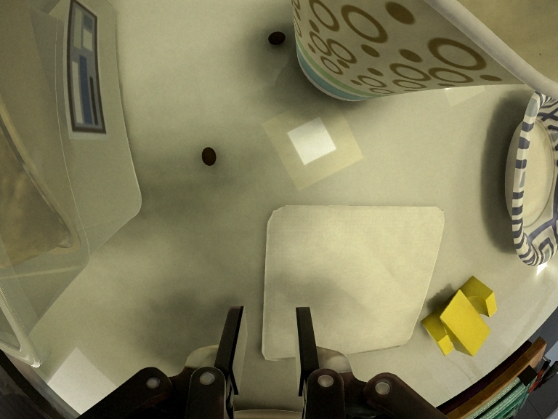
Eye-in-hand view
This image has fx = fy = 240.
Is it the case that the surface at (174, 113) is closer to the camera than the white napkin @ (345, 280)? yes
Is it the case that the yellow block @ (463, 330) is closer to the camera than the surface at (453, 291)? yes
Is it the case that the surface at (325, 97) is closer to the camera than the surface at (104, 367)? yes
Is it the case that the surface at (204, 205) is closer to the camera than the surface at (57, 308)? yes
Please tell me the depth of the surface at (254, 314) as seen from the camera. about 16.1 cm
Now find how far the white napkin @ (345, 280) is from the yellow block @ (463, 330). about 11.3 cm
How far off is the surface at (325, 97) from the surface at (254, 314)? about 14.9 cm
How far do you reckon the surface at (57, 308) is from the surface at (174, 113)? about 24.9 cm
